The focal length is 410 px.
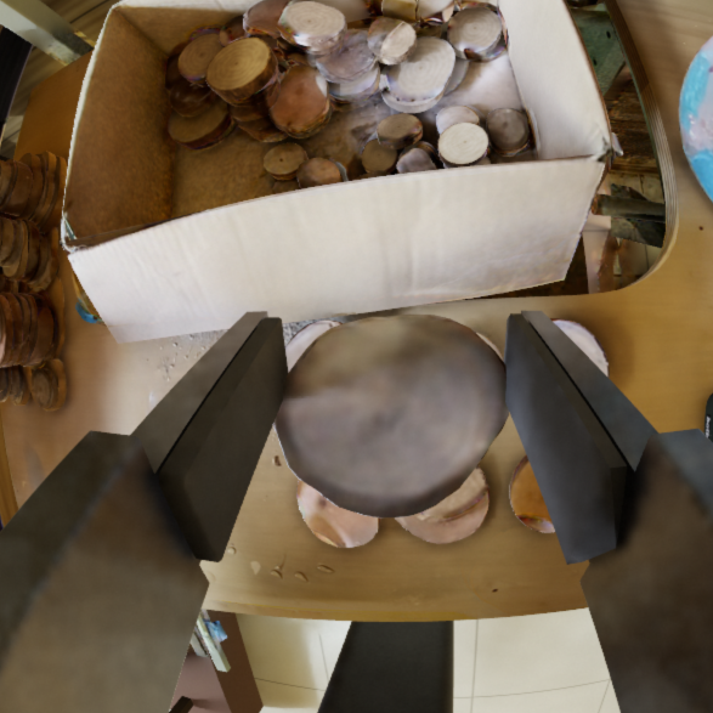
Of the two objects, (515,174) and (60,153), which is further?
(60,153)

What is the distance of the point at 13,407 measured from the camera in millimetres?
367

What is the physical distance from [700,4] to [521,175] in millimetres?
368

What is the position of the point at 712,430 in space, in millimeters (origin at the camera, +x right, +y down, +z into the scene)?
(253, 56, 213)

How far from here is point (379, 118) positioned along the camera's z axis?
1.086 feet

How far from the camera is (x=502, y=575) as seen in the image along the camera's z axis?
0.26 m

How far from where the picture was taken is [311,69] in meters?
0.30

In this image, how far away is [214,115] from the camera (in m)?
0.34

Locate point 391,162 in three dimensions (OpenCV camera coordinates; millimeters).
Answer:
(28, -165, 321)

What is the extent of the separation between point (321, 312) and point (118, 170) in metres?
0.24

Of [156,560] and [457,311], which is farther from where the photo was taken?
[457,311]

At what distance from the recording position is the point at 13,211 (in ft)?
0.96

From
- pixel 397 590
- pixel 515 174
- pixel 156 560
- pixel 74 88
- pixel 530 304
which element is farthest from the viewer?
pixel 74 88

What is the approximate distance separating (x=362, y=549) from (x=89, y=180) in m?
0.36

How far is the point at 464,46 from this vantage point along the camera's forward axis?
0.982 ft

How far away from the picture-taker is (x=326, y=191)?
7.57 inches

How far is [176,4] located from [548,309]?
0.42 m

